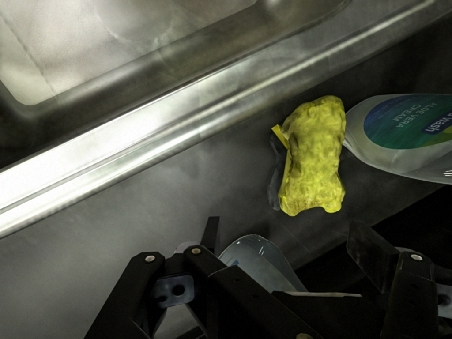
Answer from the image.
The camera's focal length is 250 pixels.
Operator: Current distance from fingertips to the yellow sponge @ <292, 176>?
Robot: 5.8 cm
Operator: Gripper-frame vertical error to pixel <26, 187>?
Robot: 2.0 cm up
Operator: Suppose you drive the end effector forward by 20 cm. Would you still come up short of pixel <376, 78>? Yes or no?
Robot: no
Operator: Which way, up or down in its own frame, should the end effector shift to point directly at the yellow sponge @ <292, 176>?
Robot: up
